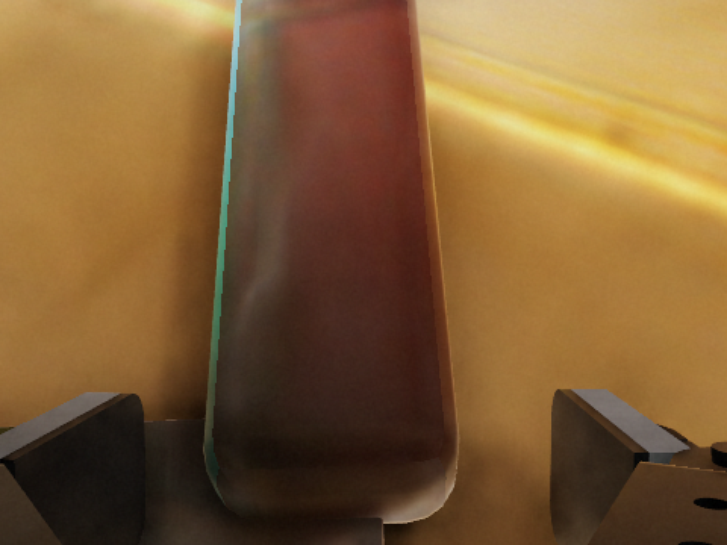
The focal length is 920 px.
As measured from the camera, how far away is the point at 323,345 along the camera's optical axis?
0.427ft

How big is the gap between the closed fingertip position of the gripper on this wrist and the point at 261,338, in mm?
21

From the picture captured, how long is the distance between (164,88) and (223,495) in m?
0.101

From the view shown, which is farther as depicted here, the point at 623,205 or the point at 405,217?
the point at 623,205

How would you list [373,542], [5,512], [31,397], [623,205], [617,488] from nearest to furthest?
[5,512] < [617,488] < [373,542] < [31,397] < [623,205]

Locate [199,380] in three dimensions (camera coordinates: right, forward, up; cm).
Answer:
(-2.8, 15.7, -1.9)

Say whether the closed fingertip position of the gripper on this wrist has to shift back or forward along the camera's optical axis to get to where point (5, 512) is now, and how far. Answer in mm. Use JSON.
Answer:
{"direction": "back", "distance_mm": 73}

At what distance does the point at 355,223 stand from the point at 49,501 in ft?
0.205

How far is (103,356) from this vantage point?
160 mm

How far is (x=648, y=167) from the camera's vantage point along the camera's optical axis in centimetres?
18.3

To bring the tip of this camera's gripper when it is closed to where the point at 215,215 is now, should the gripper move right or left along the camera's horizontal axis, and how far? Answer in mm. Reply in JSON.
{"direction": "left", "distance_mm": 26}

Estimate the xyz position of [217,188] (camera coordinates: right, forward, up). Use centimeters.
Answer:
(-2.9, 18.1, 1.7)

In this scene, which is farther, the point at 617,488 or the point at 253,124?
the point at 253,124

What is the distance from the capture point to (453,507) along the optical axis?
14.4 cm

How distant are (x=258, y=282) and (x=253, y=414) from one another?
0.85 inches

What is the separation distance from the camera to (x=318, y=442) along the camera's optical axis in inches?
4.82

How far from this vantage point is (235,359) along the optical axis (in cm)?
13.0

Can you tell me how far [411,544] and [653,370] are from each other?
0.170 feet

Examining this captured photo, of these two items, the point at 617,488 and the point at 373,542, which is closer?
the point at 617,488

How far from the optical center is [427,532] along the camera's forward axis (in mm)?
142

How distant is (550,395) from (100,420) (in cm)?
7.6

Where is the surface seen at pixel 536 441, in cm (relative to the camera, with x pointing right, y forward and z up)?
(2.8, 15.0, -2.8)

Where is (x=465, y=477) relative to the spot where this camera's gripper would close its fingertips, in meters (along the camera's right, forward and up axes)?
(0.019, 0.014, -0.006)

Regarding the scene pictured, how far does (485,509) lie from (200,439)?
0.149 feet

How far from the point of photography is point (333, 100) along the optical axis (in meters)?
0.158

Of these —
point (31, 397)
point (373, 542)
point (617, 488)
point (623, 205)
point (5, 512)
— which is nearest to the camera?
point (5, 512)

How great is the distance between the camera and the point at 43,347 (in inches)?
6.33
